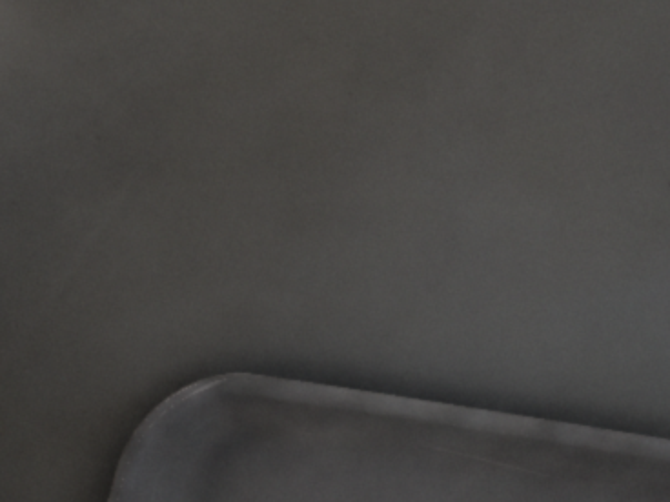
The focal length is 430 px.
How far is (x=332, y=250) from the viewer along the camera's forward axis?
0.141 m

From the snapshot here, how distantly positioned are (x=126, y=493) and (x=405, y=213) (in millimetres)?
110

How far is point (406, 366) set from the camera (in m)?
0.124

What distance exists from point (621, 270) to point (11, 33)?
21.8 cm

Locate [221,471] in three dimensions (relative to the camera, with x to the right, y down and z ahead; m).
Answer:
(-0.030, 0.063, 0.119)

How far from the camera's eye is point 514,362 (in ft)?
0.392

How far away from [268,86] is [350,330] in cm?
8.8

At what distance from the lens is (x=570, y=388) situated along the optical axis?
114 millimetres

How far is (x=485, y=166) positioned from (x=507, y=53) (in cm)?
4.3

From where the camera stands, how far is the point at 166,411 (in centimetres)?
11.7

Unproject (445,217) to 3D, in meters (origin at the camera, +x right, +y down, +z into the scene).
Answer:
(0.037, -0.009, 0.139)

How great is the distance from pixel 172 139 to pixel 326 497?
0.124 meters

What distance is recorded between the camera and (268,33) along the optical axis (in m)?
0.173

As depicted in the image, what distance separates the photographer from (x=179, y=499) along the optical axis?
116mm

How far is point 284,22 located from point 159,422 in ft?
0.450

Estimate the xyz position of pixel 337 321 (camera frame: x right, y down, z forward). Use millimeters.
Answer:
(3, 23, 133)

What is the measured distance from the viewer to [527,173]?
0.140 metres

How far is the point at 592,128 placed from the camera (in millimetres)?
142

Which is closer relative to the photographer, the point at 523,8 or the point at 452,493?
the point at 452,493
